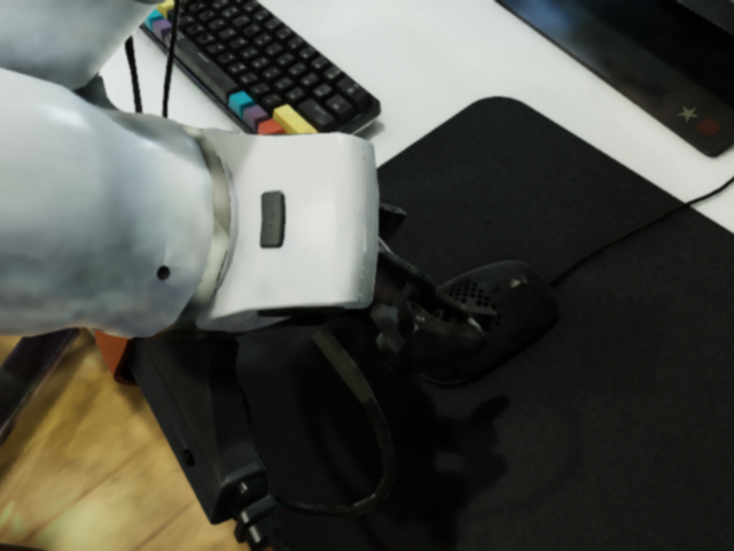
Prompt: How far does the camera sit from the surface at x=614, y=524? Measure in cm. Format: JSON
Response: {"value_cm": 44.5}

Prompt: How far does the camera sit from the surface at x=437, y=208? Measure in cm. Format: JSON
Response: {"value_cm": 60.3}

Prompt: How far does the camera sit from the surface at x=140, y=154? Measure in cm. Format: JSON
Response: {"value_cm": 25.7}

Prompt: How far does the camera sit from the surface at x=427, y=83? Measure in cm. Format: JSON
Response: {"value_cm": 69.9}

Prompt: How far does the camera sit from the surface at x=2, y=389? Measure in cm. Format: JSON
Response: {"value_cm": 127.1}

Prompt: How far does the camera sit from the surface at x=539, y=96? Measure in cm. Format: JSON
Response: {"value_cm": 67.9}

Prompt: So how far away from us is the surface at x=46, y=406 in this picture? Measure in cm. Format: JSON
Response: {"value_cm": 135.8}

